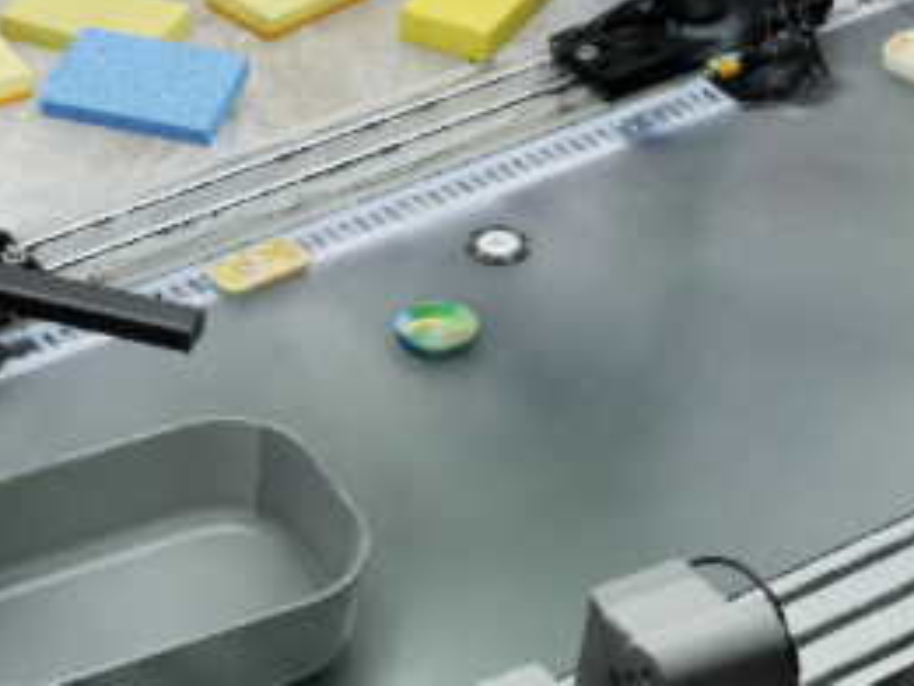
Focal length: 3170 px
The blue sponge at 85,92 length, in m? 0.12 metres
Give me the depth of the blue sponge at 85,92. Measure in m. 2.09 metres
